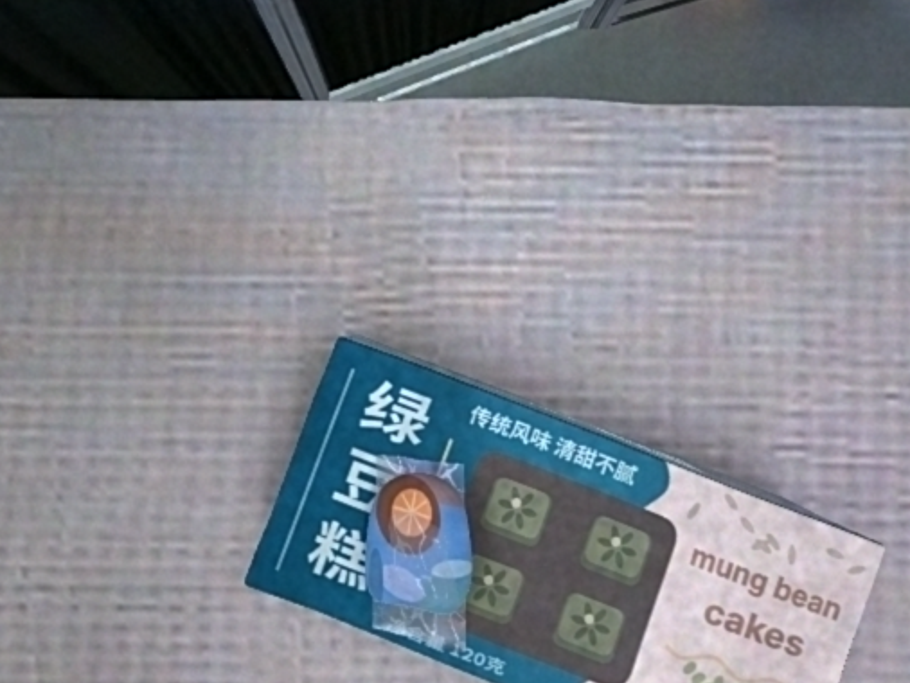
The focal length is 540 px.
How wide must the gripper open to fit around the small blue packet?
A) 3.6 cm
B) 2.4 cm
A
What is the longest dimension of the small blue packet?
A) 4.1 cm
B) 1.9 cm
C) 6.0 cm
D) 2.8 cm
C
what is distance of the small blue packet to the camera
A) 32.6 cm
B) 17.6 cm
B
